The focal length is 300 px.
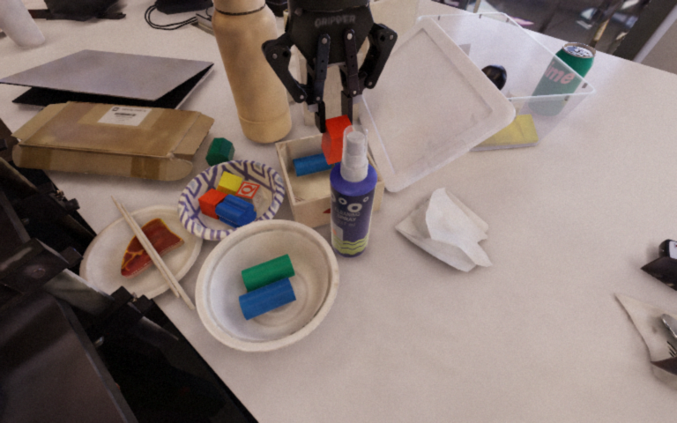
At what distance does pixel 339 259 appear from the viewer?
40.4 centimetres

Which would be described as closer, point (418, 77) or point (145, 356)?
point (418, 77)

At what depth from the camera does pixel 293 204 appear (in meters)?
0.38

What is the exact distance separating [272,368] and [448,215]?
29.4cm

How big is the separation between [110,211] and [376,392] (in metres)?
0.46

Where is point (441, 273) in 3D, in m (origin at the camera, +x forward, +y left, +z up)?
(0.392, -0.136, -0.082)

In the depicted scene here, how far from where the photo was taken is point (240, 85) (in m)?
0.46

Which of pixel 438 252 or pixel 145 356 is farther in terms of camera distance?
pixel 145 356

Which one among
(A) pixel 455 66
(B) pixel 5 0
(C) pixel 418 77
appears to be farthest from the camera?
(B) pixel 5 0

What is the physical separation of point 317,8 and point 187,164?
0.34 metres

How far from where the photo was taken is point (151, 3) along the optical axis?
979mm

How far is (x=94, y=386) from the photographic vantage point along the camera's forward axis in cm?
18.9

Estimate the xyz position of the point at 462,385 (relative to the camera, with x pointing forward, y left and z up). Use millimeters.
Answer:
(313, -131, -184)

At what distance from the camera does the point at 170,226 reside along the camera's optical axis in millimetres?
434

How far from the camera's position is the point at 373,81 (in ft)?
1.06

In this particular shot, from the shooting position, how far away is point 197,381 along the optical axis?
0.76m

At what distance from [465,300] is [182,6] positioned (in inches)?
44.51
